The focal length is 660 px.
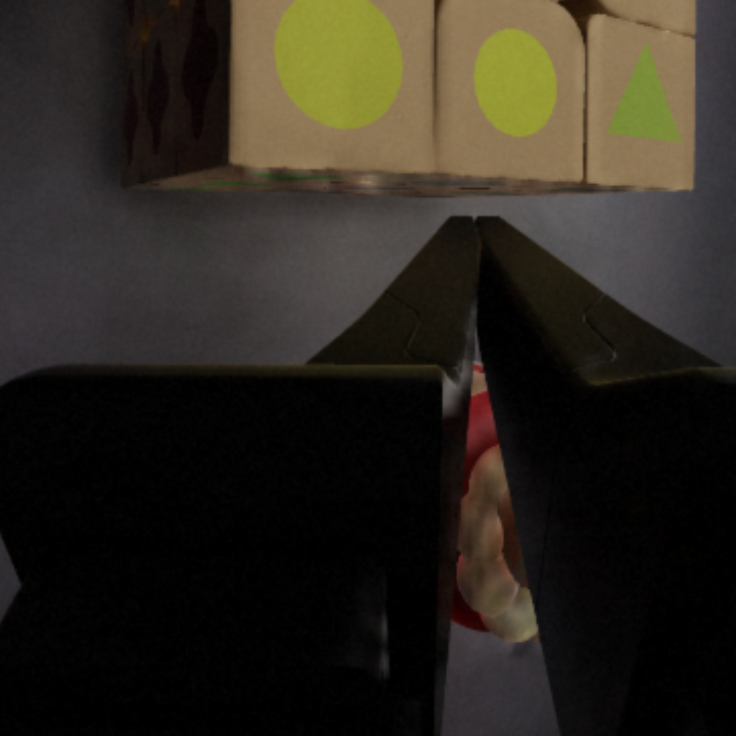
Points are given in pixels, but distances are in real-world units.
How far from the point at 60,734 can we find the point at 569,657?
4.7 cm

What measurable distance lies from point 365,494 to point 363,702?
12mm

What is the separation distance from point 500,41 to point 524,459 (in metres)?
0.058

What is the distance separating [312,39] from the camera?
0.076m

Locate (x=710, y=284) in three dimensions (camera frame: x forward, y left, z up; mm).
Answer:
(257, -141, 35)

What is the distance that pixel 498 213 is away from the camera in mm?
202

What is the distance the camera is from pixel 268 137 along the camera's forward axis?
7.6 centimetres

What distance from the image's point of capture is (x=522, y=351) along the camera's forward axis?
0.078 m

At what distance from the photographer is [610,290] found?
231 mm

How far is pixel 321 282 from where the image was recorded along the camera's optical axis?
17.9cm

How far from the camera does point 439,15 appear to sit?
8.3cm

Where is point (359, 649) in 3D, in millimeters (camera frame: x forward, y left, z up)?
(44, 0, -15)

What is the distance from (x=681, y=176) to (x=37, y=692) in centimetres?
11.4

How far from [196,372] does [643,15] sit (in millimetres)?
103

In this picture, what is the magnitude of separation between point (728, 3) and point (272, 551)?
0.955 feet

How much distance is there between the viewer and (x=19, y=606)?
0.157 feet

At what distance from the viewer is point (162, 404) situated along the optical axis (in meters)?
0.041

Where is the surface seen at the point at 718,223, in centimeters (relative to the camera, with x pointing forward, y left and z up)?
(25.4, -14.5, 6.0)
